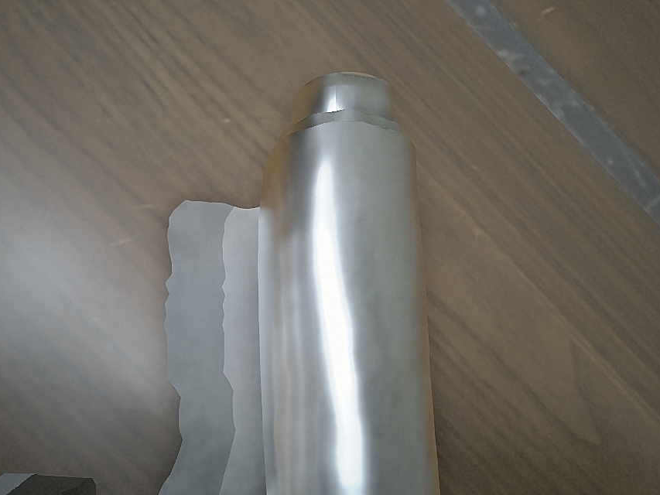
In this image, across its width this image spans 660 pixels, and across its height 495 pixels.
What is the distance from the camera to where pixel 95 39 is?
177 mm

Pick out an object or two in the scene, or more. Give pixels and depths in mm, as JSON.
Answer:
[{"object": "silver aluminum foil roll", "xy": [350, 369], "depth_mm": 126}]

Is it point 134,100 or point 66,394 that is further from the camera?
point 134,100

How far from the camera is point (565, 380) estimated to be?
0.198m

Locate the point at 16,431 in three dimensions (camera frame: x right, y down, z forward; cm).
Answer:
(-9.9, 5.8, 14.8)

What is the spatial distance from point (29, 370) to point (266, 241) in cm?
8.9

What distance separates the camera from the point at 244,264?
0.167 meters

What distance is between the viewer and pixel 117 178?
0.557 ft

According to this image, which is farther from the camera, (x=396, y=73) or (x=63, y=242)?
(x=396, y=73)

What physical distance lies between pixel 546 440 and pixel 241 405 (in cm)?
11.9

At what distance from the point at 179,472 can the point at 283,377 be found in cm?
4.5

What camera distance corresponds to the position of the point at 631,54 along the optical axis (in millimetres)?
239

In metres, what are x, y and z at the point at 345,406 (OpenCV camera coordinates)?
(0.004, 0.041, 0.124)

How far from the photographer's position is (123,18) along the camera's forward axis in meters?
0.181

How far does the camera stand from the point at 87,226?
0.539 feet

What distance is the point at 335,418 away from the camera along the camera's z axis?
4.87 inches

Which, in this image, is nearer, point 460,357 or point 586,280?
point 460,357

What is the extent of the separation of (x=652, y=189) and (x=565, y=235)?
0.172 feet
